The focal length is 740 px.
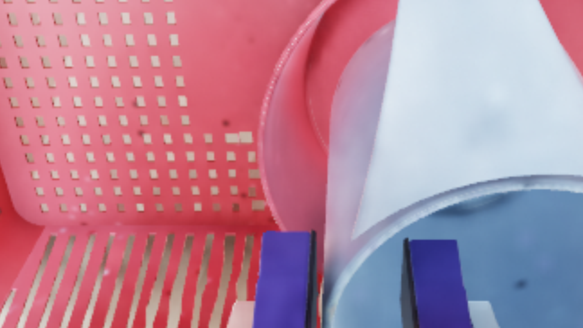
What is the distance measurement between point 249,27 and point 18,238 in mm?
115

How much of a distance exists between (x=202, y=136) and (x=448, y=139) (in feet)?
0.443

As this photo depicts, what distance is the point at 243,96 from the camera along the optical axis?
0.803 feet

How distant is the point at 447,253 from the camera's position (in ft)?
0.497

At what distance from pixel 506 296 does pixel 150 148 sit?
12.8cm

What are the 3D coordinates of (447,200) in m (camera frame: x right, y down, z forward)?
(0.028, 0.007, 0.130)

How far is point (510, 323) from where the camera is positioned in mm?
201

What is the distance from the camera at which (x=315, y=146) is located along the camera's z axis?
0.239 meters

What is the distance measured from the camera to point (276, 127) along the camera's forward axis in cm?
20.3

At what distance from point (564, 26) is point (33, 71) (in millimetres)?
165

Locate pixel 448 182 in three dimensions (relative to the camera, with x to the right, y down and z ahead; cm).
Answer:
(2.8, 0.3, 13.1)

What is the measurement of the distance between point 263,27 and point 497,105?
11.6 cm

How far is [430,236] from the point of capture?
238 millimetres

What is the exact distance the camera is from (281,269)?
14.6 centimetres

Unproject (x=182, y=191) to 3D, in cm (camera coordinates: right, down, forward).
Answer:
(-3.8, 1.0, 26.6)

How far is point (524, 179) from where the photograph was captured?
128mm

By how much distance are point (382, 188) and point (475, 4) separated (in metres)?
0.037

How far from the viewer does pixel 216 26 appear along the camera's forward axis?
233 mm
